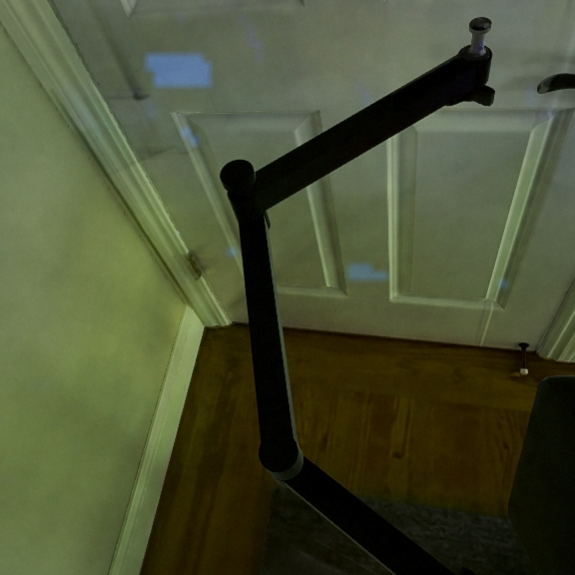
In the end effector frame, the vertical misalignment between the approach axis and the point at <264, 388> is 17.6cm down.
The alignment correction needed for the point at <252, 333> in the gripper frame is 0.9cm to the right and 15.3cm down.
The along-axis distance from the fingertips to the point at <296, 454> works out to 22.6cm.
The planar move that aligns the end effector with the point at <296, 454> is 3.8cm to the right and 20.0cm down.
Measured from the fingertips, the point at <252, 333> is 33.7cm away.
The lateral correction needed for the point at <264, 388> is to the right.
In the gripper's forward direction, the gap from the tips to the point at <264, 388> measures 26.5cm.
